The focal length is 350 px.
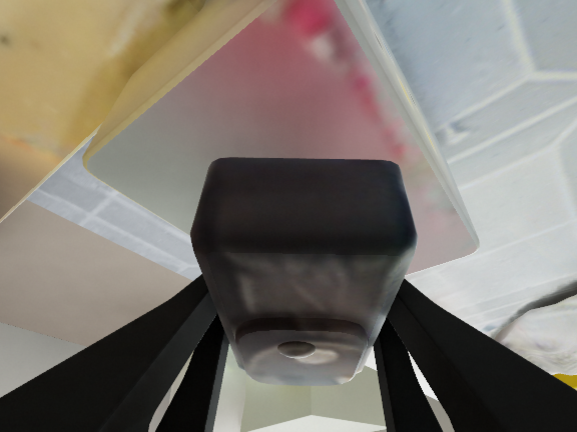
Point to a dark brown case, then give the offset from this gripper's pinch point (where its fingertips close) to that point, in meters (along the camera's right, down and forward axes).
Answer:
(339, 253), offset (0.005, -0.011, -0.047)

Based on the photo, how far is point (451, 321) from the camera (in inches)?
2.71

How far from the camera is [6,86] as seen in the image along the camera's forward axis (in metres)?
0.16

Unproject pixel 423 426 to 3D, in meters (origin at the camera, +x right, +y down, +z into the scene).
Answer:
(0.033, 0.052, 0.085)

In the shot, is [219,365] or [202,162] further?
[202,162]

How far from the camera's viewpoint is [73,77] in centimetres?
15.4

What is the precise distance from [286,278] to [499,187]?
0.21m

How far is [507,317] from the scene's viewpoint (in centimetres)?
38.8

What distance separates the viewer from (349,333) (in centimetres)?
8.9

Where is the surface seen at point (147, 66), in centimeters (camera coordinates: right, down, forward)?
(-5.5, -5.8, 13.7)

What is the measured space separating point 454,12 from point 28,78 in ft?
0.61

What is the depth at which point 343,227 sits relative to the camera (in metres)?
0.07

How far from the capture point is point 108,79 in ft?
0.51

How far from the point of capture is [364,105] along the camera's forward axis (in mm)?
102

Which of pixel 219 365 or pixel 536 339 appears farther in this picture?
pixel 536 339

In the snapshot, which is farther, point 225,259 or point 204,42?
point 204,42

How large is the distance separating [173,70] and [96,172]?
0.05 metres

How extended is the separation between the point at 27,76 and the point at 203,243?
14.5 cm
